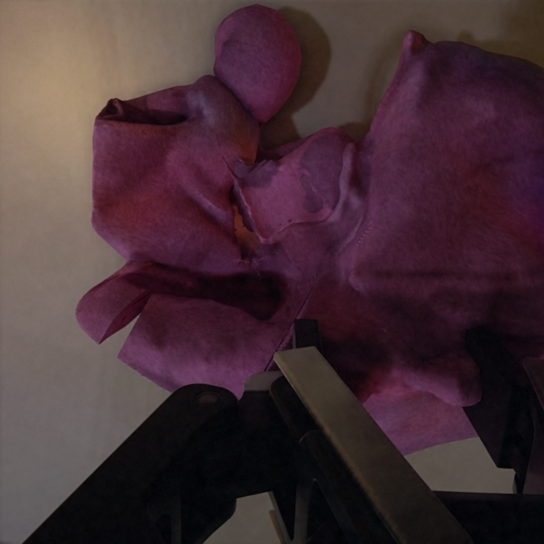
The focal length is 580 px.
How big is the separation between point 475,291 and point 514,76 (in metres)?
0.072

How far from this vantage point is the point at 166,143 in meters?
0.229

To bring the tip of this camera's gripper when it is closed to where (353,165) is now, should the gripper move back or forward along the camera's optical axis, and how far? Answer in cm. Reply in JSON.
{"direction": "forward", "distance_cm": 3.7}

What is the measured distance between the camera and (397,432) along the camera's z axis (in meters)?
0.199

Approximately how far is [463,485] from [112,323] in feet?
0.791

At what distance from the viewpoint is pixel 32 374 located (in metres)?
0.330

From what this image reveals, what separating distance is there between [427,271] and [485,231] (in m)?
0.022

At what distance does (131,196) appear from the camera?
0.758ft

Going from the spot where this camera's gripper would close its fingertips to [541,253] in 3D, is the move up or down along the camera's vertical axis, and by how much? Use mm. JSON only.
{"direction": "up", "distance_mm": 29}

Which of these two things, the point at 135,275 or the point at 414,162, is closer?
the point at 414,162

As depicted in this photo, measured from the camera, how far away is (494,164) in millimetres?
181

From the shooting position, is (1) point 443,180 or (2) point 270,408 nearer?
(2) point 270,408

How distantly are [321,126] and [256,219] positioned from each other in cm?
7.7

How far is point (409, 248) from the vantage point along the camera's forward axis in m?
0.167

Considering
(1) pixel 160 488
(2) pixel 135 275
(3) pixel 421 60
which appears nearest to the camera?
(1) pixel 160 488

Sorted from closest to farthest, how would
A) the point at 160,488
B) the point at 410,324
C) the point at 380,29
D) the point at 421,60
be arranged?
1. the point at 160,488
2. the point at 410,324
3. the point at 421,60
4. the point at 380,29

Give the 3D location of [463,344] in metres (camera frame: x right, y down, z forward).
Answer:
(0.053, 0.020, 0.159)

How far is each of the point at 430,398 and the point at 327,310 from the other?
0.047 metres

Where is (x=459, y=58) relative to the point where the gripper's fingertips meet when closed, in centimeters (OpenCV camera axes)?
(2.8, -9.2, 1.7)

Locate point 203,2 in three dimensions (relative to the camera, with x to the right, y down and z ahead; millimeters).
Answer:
(-31, -122, 262)

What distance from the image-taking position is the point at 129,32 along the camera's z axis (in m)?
0.267

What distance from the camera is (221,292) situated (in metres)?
0.273

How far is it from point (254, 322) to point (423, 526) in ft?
0.439

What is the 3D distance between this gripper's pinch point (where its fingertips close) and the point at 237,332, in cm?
5.3

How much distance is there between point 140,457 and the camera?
9.6 cm

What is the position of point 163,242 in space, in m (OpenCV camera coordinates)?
(-0.045, -0.012, 0.241)

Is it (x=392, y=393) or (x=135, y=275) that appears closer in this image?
(x=392, y=393)
